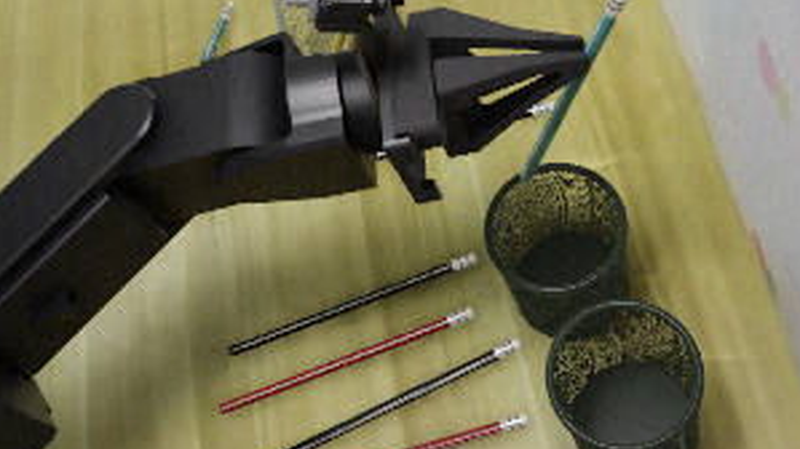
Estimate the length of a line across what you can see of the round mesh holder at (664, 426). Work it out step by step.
True size ≈ 8.6 cm
Opposite edges: (546, 391), (703, 391)
Apparent size = 703 − 546 = 157 px
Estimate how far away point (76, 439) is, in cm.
79.3
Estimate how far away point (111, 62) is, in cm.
97.7
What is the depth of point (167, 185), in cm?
59.9
